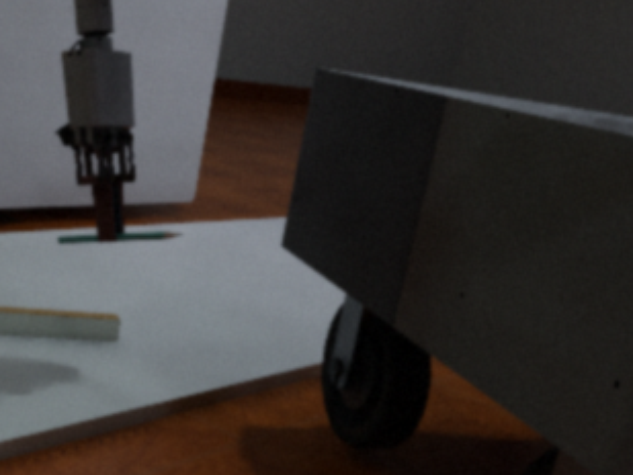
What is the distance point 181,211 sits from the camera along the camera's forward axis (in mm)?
2249

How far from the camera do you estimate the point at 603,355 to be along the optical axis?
60.4cm

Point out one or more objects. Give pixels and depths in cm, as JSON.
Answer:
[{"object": "beige wooden strip", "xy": [11, 318], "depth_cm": 113.3}]

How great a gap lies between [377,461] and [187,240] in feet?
2.945

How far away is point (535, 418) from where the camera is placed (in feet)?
2.138

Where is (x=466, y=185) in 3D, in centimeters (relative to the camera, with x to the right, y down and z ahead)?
(10.8, -3.8, 75.8)

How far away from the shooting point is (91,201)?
1952 millimetres

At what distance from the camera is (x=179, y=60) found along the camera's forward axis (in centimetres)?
205.9

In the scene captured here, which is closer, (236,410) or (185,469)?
(185,469)

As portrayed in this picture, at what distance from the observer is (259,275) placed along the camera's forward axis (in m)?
1.697

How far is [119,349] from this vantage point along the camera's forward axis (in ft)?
3.850

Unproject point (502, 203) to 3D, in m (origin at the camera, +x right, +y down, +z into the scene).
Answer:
(0.127, -0.022, 0.713)

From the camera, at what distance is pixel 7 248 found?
1536 millimetres

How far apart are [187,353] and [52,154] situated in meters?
0.776

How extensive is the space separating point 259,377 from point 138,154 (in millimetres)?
969

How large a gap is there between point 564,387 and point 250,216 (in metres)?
1.770
